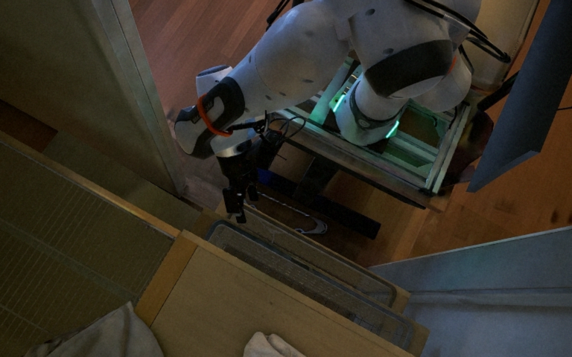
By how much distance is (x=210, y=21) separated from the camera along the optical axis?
7.299 ft

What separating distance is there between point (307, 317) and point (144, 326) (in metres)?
0.32

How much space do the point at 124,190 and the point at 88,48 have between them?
689 mm

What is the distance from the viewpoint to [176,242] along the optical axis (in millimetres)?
944

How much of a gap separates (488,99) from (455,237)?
3.272 feet

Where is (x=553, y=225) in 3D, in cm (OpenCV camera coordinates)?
(124.5, 22.0, 217.1)

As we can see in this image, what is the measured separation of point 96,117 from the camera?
1.37 metres

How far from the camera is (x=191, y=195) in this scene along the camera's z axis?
6.561 feet

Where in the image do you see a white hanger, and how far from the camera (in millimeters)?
[317,229], 2027 millimeters

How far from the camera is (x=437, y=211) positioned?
4.085 feet

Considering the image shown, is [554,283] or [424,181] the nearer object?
[554,283]

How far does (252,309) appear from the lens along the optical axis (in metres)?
0.93

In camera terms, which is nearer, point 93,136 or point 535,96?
point 535,96

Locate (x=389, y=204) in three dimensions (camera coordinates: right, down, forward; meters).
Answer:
(0.468, 0.119, 2.102)

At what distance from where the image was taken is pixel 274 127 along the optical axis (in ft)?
4.07

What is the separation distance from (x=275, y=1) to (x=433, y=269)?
5.213 ft

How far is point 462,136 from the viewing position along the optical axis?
1.26 meters

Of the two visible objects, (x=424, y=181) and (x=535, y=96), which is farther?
(x=424, y=181)
